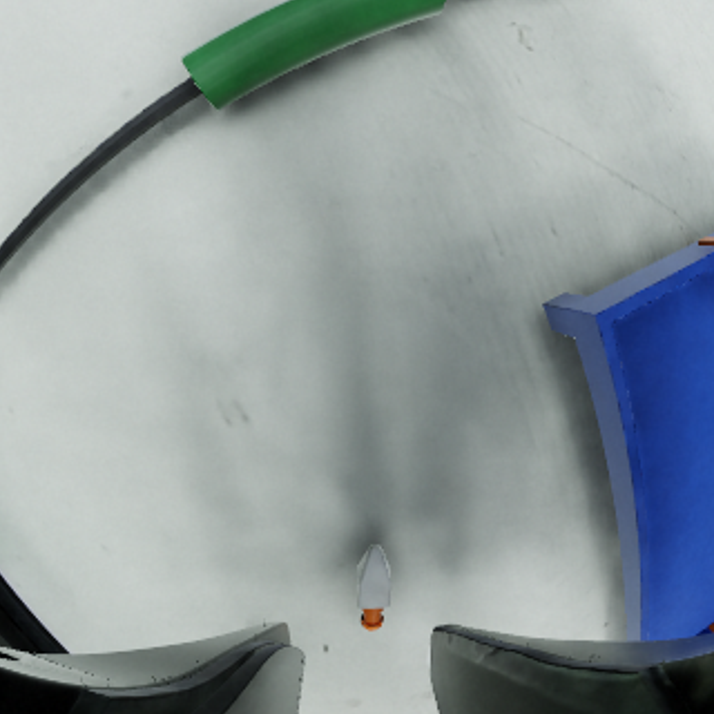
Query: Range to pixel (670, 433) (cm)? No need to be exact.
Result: 8
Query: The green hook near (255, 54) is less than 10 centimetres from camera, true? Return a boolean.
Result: true
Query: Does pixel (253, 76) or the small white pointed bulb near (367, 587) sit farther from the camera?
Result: small white pointed bulb near (367, 587)
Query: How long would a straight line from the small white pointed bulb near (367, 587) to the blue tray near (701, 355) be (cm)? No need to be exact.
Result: 11
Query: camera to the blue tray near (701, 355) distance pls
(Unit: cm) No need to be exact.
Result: 8
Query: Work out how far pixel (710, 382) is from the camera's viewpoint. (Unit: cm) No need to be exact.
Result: 8
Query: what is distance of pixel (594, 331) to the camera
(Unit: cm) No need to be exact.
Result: 7
